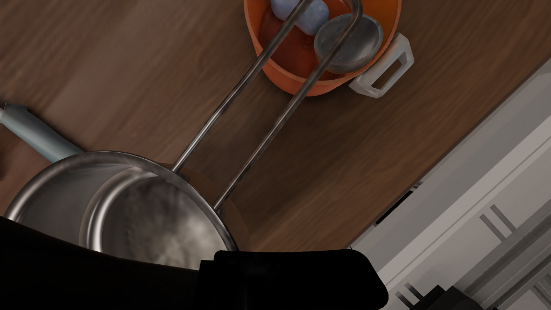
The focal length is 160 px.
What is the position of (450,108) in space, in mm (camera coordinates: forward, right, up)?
(134, 145, 38)

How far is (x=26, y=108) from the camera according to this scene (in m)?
0.125

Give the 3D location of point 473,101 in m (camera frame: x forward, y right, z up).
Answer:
(0.134, 0.164, 0.044)

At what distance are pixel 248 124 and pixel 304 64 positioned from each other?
6.3 cm

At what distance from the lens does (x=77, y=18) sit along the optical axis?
0.394ft

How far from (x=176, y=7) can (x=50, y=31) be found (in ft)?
0.313

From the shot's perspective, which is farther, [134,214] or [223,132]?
[223,132]

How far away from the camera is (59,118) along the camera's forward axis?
127mm

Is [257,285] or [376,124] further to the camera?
[376,124]

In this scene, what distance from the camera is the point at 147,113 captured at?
128mm

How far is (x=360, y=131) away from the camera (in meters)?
0.134

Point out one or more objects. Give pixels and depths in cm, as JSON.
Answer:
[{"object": "silver container", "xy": [135, 195], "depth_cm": 7.9}]

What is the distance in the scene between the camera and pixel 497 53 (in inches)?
5.12

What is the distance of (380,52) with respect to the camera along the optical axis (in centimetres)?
9.0

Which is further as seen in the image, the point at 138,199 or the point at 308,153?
the point at 308,153

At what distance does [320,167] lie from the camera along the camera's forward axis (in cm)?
13.6

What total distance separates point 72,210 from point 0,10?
0.584 feet

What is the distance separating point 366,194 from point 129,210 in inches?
6.39
